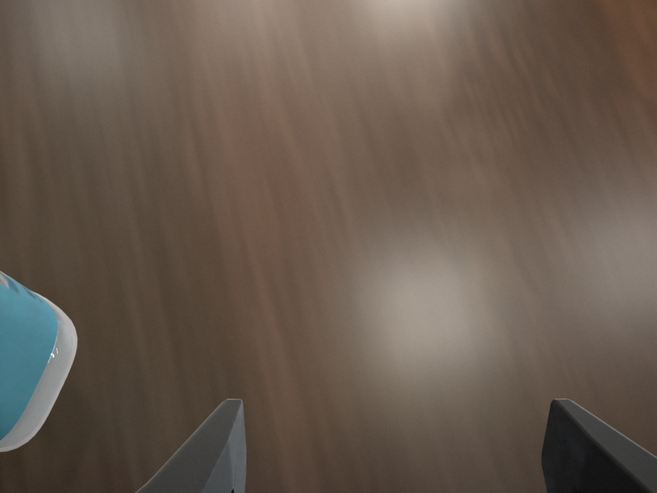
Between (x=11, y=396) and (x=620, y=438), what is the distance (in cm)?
17.5

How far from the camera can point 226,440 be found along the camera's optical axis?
4.04 inches

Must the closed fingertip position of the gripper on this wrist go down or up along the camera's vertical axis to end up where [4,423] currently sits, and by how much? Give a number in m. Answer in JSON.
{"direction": "down", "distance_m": 0.022}

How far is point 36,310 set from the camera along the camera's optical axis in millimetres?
218

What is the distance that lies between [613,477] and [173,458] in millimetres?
58

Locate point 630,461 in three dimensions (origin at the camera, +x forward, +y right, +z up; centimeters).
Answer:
(9.5, 3.9, -2.8)

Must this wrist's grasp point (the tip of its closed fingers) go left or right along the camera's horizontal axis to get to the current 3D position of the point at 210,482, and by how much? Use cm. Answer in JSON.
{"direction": "left", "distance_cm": 2.6}

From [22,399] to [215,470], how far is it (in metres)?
0.15

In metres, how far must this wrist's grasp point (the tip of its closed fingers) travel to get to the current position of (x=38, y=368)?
0.14

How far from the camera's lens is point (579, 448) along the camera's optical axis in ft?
0.35

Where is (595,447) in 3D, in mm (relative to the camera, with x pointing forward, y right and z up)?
(101, 37, -28)

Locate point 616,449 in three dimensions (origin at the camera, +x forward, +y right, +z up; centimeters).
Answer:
(9.9, 3.9, -2.7)

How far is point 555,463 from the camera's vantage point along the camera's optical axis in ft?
0.39

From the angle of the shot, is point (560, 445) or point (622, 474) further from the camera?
point (560, 445)

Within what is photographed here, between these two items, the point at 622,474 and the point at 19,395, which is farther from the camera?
the point at 19,395

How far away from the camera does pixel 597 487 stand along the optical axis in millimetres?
101

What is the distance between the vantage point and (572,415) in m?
0.11

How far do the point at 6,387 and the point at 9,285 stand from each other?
0.100 feet

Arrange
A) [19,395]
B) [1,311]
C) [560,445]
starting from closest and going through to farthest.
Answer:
[560,445]
[1,311]
[19,395]

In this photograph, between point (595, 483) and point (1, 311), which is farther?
point (1, 311)

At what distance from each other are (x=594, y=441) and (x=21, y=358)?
16.8cm

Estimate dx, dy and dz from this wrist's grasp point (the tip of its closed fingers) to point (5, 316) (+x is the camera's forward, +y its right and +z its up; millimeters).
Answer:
(74, -99, 12)

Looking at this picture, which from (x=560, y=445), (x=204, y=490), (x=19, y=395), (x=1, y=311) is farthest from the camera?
(x=19, y=395)

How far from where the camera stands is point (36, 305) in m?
0.22

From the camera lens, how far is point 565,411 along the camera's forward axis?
114mm

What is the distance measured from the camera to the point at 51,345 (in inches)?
9.02
